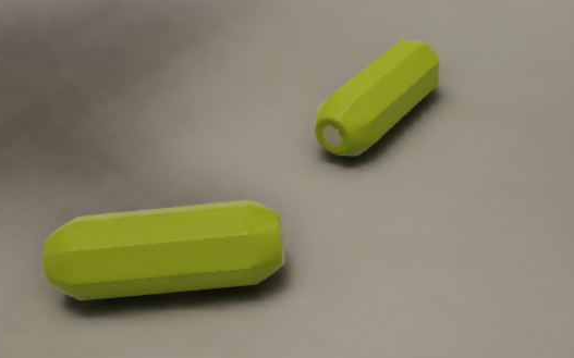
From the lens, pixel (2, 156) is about 9 inches away.
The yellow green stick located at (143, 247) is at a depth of 6 inches.
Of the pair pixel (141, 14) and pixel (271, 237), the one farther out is pixel (141, 14).
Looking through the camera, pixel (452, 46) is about 10 inches away.
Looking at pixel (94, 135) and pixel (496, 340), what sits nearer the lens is pixel (496, 340).
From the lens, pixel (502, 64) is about 9 inches away.
